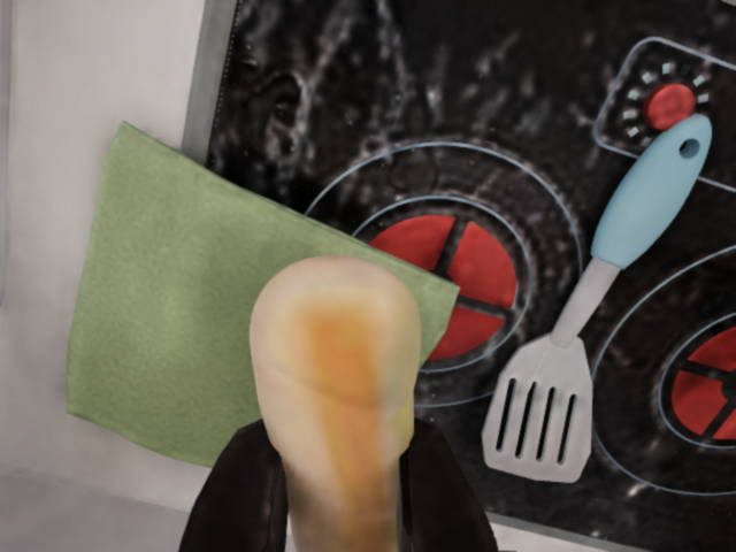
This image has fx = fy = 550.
In the camera picture, the vertical way to aim at the grey spatula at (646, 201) is up.
The grey spatula lies to the gripper's right.
